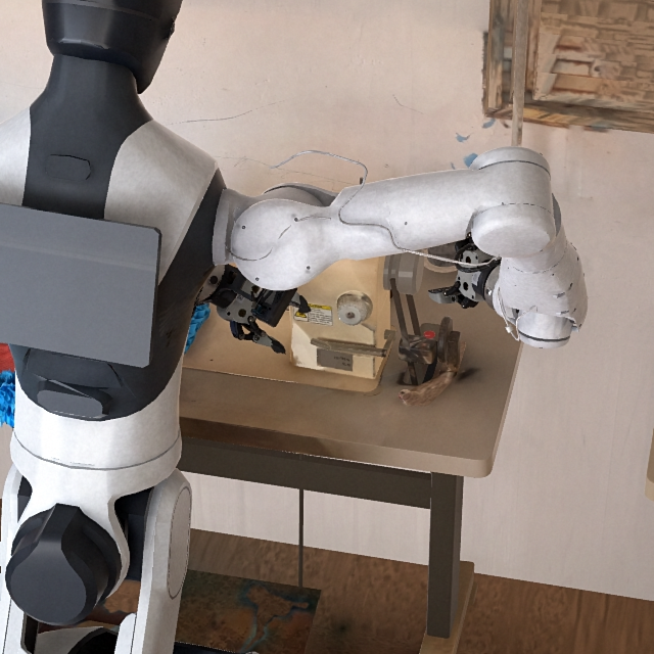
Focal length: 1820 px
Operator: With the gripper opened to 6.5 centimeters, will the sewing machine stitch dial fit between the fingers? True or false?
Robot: true
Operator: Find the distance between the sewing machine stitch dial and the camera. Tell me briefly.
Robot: Maybe 268 centimeters.
